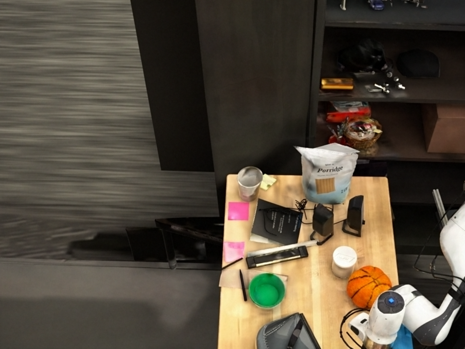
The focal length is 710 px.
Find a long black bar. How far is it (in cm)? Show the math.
Pixel: (300, 252)
Edges: (246, 263), (307, 251)
Size in pixels = √((307 − 246)² + (263 − 251)²) = 62 px
Physical size ≈ 21.3 cm
Depth = focal length × physical size / size in pixels = 710 × 21.3 / 62 = 243.9 cm
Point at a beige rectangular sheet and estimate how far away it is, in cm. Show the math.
Pixel: (229, 275)
Edges: (220, 277), (240, 279)
Size in pixels = √((240 − 220)² + (279 − 277)²) = 20 px
Physical size ≈ 6.9 cm
Depth = focal length × physical size / size in pixels = 710 × 6.9 / 20 = 244.9 cm
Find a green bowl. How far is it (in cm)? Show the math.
Pixel: (273, 290)
Edges: (254, 277), (279, 303)
Size in pixels = √((279 − 254)² + (303 − 277)²) = 36 px
Physical size ≈ 12.1 cm
Depth = focal length × physical size / size in pixels = 710 × 12.1 / 36 = 238.6 cm
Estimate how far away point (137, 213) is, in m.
3.774
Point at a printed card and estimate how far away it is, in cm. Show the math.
Pixel: (286, 228)
Edges: (254, 219), (300, 229)
Size in pixels = √((300 − 254)² + (229 − 219)²) = 47 px
Physical size ≈ 17.3 cm
Depth = focal length × physical size / size in pixels = 710 × 17.3 / 47 = 261.3 cm
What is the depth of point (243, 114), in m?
2.719
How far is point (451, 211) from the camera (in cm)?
263.0
